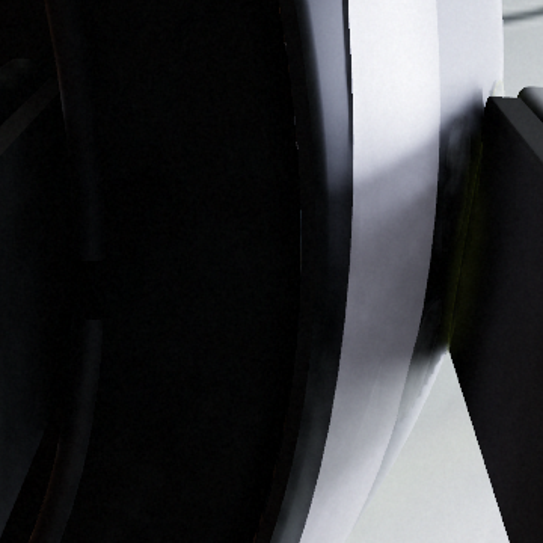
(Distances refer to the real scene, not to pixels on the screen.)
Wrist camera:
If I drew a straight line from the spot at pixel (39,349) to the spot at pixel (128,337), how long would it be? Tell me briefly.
1.0 cm
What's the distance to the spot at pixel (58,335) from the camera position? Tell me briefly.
About 8.7 cm.
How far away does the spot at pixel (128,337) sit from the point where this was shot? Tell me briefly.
The depth is 7.5 cm.
